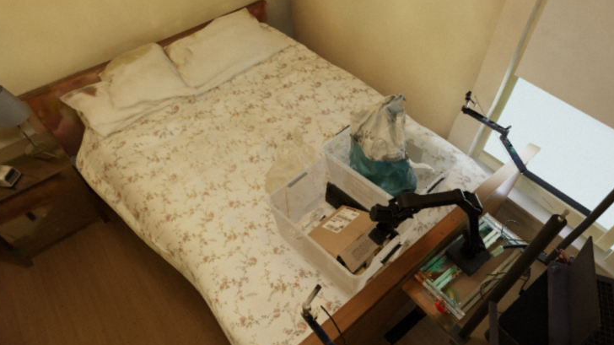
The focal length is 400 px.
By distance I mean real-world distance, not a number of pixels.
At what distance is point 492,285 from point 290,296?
85.8 centimetres

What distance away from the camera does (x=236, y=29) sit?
2740mm

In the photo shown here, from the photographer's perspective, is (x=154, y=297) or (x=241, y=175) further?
(x=154, y=297)

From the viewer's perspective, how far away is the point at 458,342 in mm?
1543

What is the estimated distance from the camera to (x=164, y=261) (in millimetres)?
2650

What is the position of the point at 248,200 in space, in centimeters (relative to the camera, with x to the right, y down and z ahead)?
(-29.8, 14.2, 200.9)

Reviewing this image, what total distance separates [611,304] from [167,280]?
2316 mm

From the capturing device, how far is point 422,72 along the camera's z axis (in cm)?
249.3

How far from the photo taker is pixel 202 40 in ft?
8.431

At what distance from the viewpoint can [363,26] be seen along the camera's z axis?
2761 millimetres

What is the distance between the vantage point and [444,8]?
2145 millimetres

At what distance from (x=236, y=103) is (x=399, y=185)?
1184 mm

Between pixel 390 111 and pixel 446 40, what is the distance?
72.5 centimetres

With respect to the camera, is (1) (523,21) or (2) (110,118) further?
(2) (110,118)

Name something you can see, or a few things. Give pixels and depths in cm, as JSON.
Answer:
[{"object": "pillow", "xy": [230, 52], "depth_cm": 262.9}, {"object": "clear plastic bin", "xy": [288, 214], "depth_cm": 185.1}, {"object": "drawstring bag", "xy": [380, 124], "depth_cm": 180.8}]

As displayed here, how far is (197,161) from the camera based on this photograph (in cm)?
213.6

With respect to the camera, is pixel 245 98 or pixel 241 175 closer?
pixel 241 175

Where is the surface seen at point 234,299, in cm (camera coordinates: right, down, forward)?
(-30.6, 53.1, 166.0)
